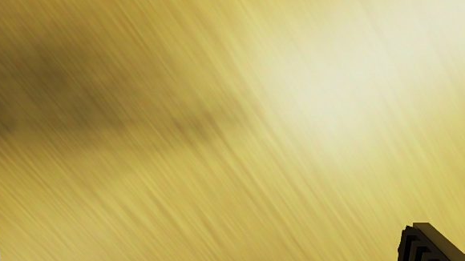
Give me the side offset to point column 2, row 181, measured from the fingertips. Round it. The off-center distance of point column 2, row 181 from the gripper centerline is 8 centimeters left.
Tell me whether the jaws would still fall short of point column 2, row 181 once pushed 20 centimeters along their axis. no
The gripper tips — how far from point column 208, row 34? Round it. From the fingertips, the distance to point column 208, row 34 comes to 8 centimeters.
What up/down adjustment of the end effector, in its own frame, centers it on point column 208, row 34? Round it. The up/down move of the end effector in its own frame that lines it up with point column 208, row 34 is 4 centimeters up.
